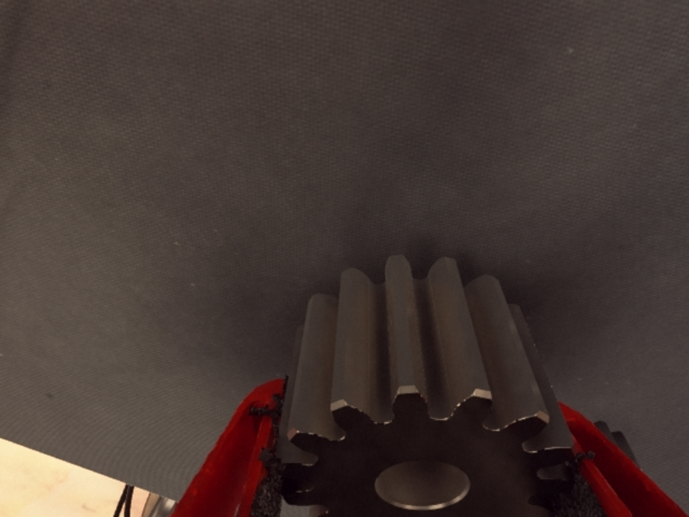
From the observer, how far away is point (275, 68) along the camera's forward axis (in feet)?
0.272

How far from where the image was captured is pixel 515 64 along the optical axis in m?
0.081

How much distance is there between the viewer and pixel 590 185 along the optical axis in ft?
0.305

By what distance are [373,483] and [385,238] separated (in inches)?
1.96

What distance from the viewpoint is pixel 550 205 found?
9.6 cm

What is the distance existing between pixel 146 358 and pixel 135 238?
0.041 metres

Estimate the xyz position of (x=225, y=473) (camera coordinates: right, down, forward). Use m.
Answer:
(-0.020, 0.037, 0.077)

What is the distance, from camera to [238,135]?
0.090m

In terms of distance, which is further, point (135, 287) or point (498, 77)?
point (135, 287)

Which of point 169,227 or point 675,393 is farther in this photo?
point 675,393

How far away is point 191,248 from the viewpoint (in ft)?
0.349

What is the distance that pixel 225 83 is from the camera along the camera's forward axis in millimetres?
85

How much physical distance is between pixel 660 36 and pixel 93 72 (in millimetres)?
101

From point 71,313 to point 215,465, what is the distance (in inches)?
2.84

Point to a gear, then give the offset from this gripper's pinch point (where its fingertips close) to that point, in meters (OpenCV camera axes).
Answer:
(381, 437), offset (-0.008, -0.008, -0.031)

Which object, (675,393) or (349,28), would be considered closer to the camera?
(349,28)

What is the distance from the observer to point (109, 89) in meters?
0.087

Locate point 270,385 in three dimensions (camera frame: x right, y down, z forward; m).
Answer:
(-0.015, 0.026, 0.095)
